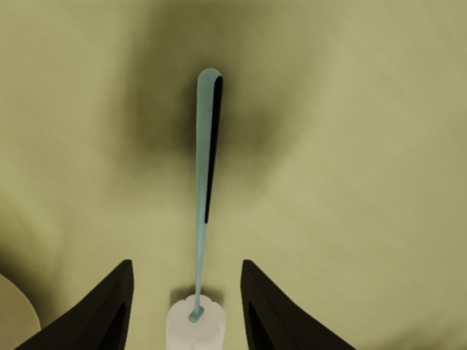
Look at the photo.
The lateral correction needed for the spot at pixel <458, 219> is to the right.
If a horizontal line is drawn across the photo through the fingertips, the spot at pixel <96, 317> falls below it.
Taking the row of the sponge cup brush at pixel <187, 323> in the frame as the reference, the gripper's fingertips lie above it.
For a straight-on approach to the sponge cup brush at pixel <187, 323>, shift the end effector 2 millimetres left and 109 millimetres down.
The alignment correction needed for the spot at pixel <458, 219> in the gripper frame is 199 millimetres right and 36 millimetres down.
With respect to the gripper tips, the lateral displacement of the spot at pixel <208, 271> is 15 millimetres right.
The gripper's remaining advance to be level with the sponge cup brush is 57 millimetres.
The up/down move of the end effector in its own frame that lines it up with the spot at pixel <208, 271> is 87 millimetres down.
